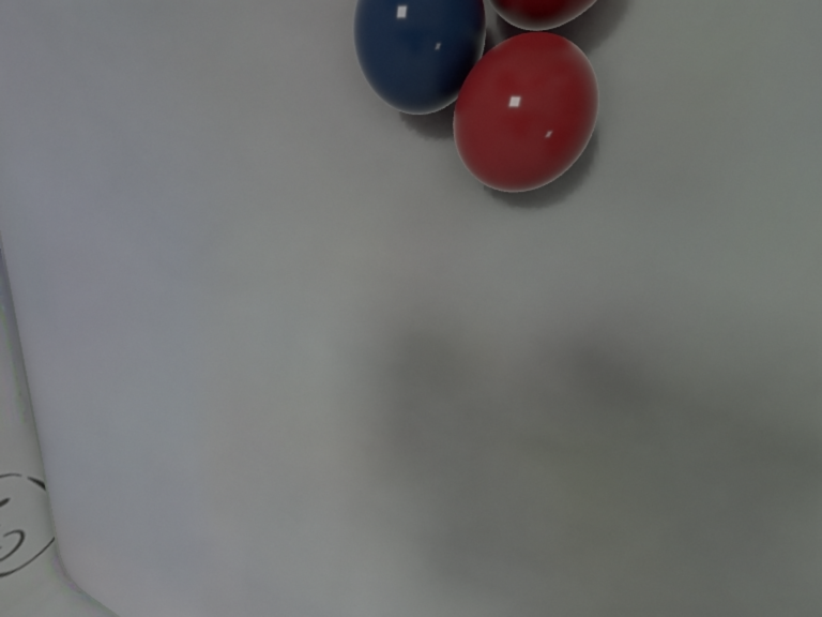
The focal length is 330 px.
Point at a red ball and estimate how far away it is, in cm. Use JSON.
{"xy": [515, 98], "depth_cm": 7.1}
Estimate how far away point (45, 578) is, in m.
0.28
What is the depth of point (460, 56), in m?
0.08
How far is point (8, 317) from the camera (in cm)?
22.0
